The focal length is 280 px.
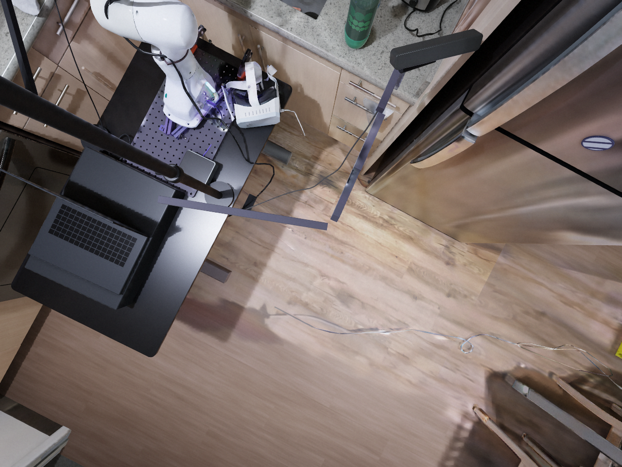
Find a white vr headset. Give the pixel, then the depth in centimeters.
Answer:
(262, 115), 100.4 centimeters

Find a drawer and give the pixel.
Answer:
(345, 130)

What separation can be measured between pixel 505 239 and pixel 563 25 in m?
1.17

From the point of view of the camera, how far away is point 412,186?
52.06 inches

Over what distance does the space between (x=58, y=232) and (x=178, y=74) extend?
2.228 feet

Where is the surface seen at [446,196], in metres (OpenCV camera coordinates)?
(0.604, -0.165, 1.225)

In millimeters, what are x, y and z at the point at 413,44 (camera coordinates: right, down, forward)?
(204, -375, 548)

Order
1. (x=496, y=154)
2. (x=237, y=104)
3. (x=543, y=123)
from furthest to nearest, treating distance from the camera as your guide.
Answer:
(x=237, y=104) → (x=496, y=154) → (x=543, y=123)

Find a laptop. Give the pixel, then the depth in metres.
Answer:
(71, 221), 0.955 metres

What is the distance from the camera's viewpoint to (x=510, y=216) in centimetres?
109.7

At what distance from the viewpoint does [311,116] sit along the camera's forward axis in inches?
63.11

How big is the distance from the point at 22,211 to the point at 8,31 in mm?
660

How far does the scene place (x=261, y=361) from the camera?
1.81 meters

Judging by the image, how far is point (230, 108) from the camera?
1.04 m

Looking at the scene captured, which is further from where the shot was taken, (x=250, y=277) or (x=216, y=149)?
(x=250, y=277)

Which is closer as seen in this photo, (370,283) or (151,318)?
(151,318)

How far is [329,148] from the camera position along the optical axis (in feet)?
6.03

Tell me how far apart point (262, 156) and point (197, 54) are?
0.79m

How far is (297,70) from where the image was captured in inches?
48.04

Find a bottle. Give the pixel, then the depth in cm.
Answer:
(363,18), 83.1 cm

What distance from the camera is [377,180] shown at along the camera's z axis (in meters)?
1.51
